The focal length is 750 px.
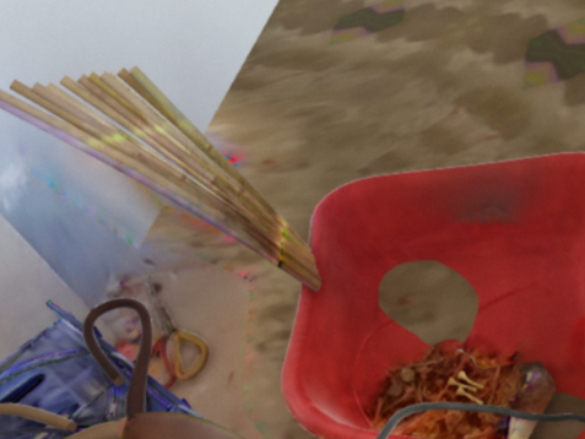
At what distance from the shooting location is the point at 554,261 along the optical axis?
1012 millimetres

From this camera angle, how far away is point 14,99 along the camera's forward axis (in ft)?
2.769

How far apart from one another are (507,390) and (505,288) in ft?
0.587

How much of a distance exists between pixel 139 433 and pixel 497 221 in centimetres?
76.0

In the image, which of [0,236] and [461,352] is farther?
[0,236]

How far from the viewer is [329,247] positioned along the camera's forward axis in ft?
3.483

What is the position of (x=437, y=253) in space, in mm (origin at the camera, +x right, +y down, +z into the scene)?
(217, 51, 1104)

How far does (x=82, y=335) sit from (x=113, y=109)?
38.6 centimetres

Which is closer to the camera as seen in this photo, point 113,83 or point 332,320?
point 113,83

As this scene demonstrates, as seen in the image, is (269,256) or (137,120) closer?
(137,120)

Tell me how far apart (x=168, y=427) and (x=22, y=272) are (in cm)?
68.7

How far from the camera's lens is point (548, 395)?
848 millimetres

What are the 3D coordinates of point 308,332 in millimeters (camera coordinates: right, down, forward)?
(21, 138, 918)

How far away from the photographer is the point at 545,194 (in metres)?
1.030

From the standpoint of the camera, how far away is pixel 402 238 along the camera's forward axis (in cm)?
112.8

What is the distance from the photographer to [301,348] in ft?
2.928

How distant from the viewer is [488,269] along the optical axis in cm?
105.0
